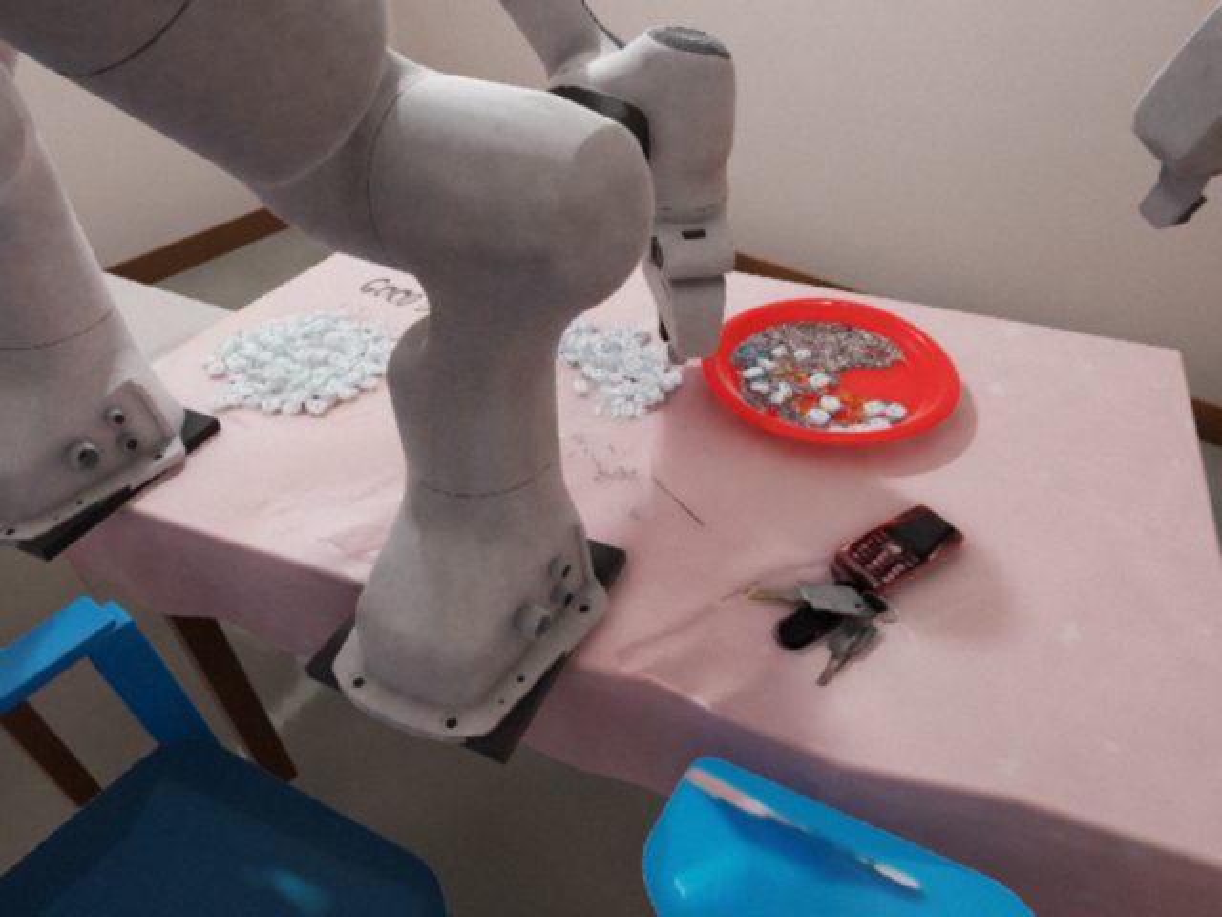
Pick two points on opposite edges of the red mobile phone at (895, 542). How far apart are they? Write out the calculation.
Physical span ≈ 5.4 cm
Edge pixels: (884, 523), (914, 576)
Apparent span = √((914 − 884)² + (576 − 523)²) = 61 px
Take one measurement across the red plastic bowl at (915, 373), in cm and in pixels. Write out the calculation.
Physical span ≈ 26.7 cm
Edge pixels: (702, 371), (958, 371)
Apparent span = 958 − 702 = 256 px
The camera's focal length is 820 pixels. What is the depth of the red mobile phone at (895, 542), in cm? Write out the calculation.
Depth = focal length × physical span ÷ apparent span = 820 × 5.4 ÷ 61 = 72.6 cm
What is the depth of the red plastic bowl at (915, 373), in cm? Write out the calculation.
Depth = focal length × physical span ÷ apparent span = 820 × 26.7 ÷ 256 = 85.5 cm
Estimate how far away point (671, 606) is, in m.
0.66
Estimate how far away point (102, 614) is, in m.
0.71
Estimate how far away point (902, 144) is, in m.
1.89
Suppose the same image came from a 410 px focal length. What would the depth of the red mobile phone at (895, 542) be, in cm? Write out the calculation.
Depth = focal length × physical span ÷ apparent span = 410 × 5.4 ÷ 61 = 36.3 cm
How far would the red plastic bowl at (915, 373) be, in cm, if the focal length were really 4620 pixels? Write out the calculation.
Depth = focal length × physical span ÷ apparent span = 4620 × 26.7 ÷ 256 = 481.9 cm
